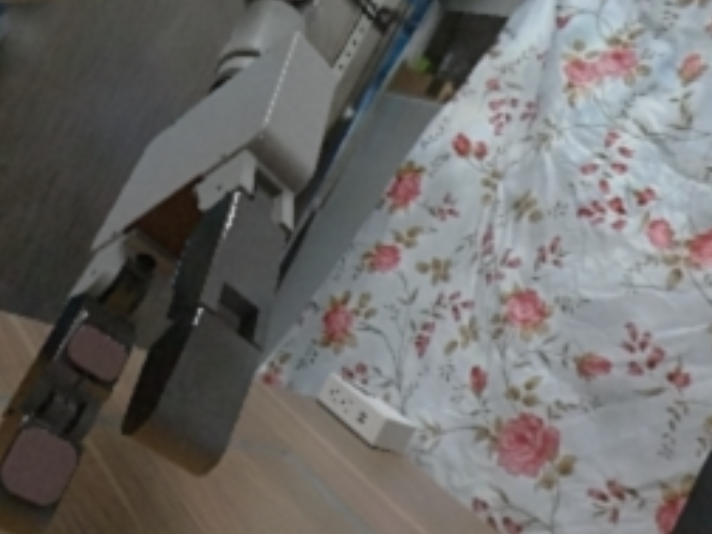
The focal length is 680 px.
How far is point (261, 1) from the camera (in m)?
0.541
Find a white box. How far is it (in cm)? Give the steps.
Location: (354, 411)
Opposite edges: (324, 384), (406, 446)
Apparent size = √((406 − 324)² + (446 − 384)²) = 103 px
Actual size ≈ 15.1 cm
Distance = focal length × actual size / apparent size = 680 × 15.1 / 103 = 99.7 cm
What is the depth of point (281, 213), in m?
0.344
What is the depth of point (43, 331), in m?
0.716
